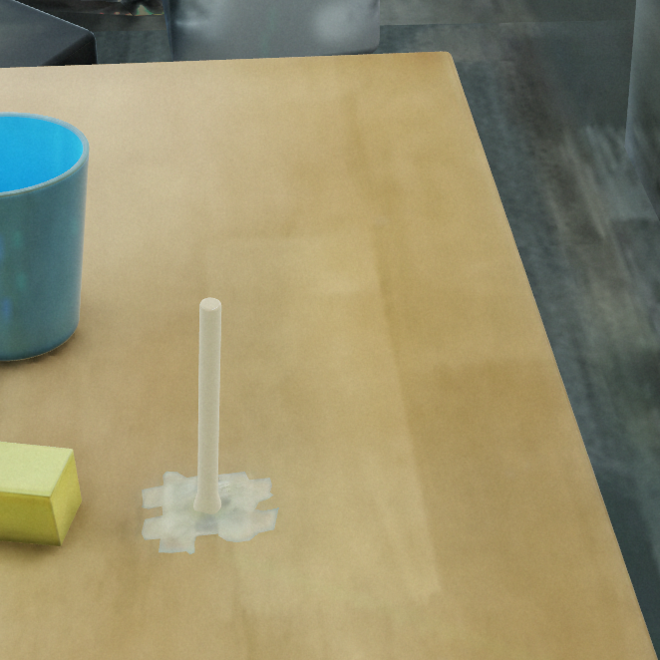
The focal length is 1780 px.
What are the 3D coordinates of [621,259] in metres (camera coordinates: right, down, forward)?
(0.380, -0.092, 2.306)

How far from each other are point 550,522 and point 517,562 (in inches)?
1.04

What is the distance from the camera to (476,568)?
0.624 meters

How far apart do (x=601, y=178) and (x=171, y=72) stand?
1.579 metres

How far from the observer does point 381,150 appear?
2.983 ft

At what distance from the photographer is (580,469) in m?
0.673

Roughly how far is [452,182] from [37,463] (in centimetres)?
31.5

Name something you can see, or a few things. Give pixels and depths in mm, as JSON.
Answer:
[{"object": "yellow block", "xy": [18, 477], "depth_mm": 629}, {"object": "stick", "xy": [208, 469], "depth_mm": 637}, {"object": "blue cup", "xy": [11, 275], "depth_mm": 713}]

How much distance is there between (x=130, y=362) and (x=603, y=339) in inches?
57.49

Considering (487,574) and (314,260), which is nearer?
(487,574)

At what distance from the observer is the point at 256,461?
681 millimetres

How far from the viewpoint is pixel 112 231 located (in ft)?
2.751

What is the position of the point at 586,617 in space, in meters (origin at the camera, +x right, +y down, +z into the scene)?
(0.087, 0.097, 0.601)

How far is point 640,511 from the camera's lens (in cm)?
185.6

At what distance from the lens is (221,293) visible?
2.587ft

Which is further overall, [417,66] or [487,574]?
[417,66]

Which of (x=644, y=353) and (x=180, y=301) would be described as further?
(x=644, y=353)

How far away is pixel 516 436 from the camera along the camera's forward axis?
0.692 metres
